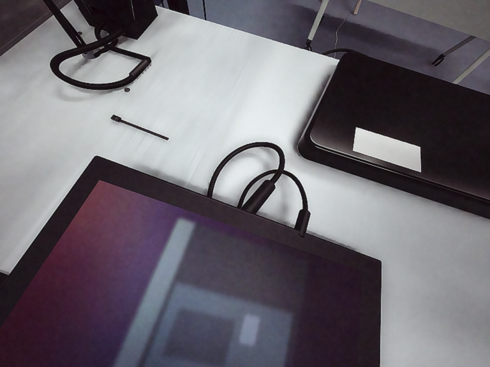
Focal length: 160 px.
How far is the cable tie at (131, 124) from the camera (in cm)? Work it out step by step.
True size ≈ 5.7 cm
Opposite edges: (111, 116), (168, 139)
Size in the image = √((168 - 111)² + (139 - 116)²) = 61 px
Distance from the camera = focal length × true size / size in the image = 160 × 5.7 / 61 = 15.0 cm
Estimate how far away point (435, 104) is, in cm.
14.4
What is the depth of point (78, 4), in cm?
16.7
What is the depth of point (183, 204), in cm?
8.0
